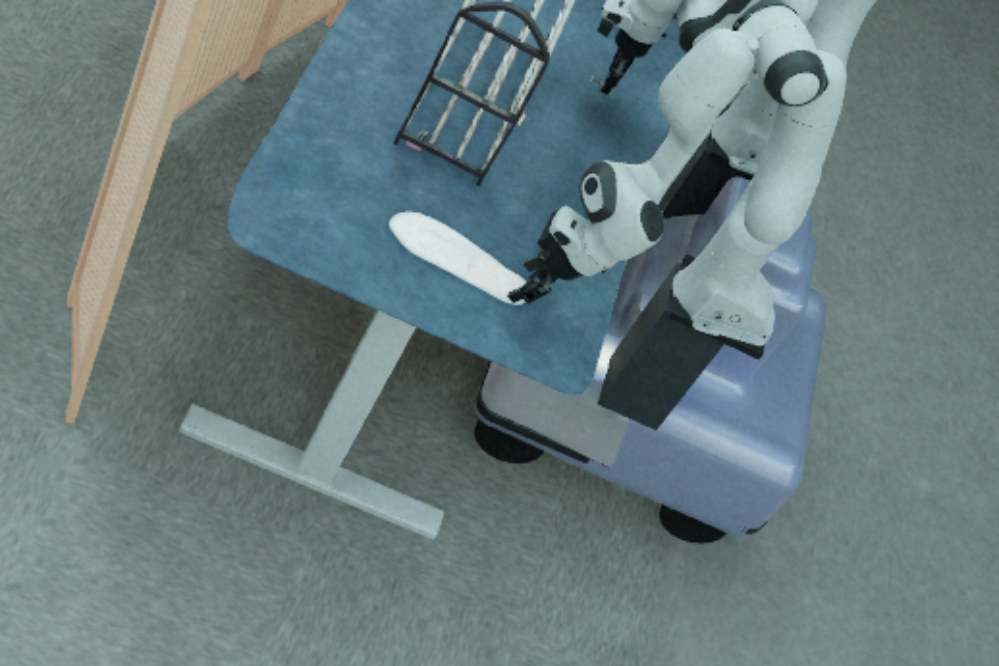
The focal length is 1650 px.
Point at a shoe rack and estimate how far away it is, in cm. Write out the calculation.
Location: (531, 51)
Endpoints: (461, 5), (553, 51)
Span in pixels = √((553 − 461)² + (51 − 5)²) = 103 px
True span ≈ 18.3 cm
Distance from the camera = focal length × true span ÷ span in pixels = 1650 × 18.3 ÷ 103 = 293.2 cm
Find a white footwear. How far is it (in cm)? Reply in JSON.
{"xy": [485, 267], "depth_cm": 310.7}
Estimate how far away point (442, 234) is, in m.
3.101
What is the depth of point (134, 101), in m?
3.183
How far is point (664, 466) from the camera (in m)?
3.656
